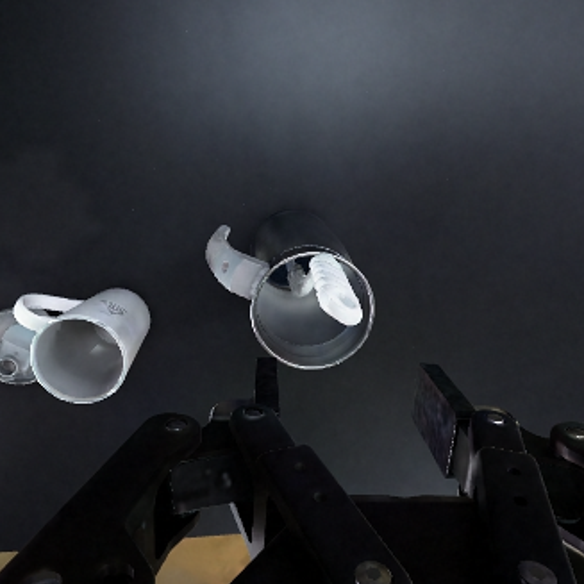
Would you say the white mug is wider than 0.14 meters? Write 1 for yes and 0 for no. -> 0
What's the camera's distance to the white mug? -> about 0.454 meters
